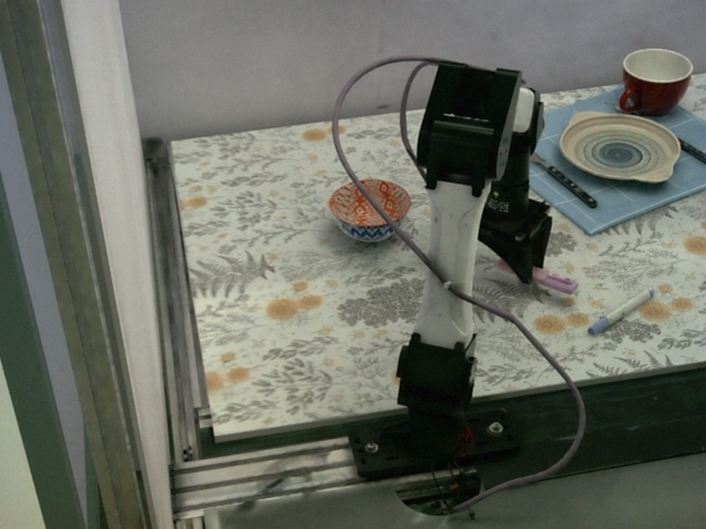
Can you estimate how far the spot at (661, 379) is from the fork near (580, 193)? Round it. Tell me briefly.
It comes to 0.4 m.
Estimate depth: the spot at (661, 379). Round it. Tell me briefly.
Looks like 1.6 m.
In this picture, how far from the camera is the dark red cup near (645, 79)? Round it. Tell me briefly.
It's about 2.1 m away.
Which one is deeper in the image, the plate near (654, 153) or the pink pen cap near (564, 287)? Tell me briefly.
I think the plate.
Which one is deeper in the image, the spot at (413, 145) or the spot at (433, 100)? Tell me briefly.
That's the spot at (413, 145).
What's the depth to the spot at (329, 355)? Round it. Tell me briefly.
About 1.7 m from the camera.
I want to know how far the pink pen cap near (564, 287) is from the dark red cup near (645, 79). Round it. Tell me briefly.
About 0.5 m.
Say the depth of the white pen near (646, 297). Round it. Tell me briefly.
Around 1.7 m.
